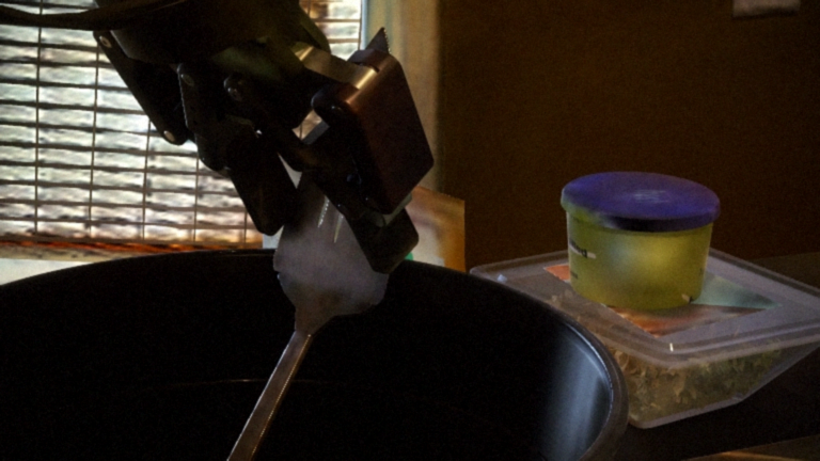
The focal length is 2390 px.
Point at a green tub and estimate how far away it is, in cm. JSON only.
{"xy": [608, 280], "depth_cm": 147.7}
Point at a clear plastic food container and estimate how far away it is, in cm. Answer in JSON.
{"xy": [675, 392], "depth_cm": 144.9}
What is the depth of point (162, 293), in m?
0.979
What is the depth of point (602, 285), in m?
1.481
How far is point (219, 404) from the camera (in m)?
0.994
